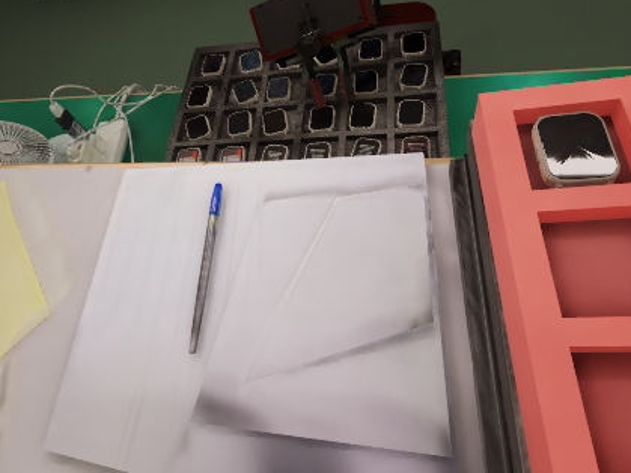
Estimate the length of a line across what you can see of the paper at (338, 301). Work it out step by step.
Physical size ≈ 18.7 cm
Edges: (320, 439), (354, 188)
Size in the image = √((354 − 320)² + (439 − 188)²) = 253 px
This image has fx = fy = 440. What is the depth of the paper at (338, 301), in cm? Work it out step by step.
Distance from the camera = focal length × physical size ÷ size in the image = 440 × 18.7 ÷ 253 = 32.5 cm
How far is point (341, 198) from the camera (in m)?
0.366
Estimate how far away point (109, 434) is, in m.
0.320
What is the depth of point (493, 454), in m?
0.259
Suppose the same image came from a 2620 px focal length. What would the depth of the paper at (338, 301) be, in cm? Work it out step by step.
Distance from the camera = focal length × physical size ÷ size in the image = 2620 × 18.7 ÷ 253 = 193.7 cm
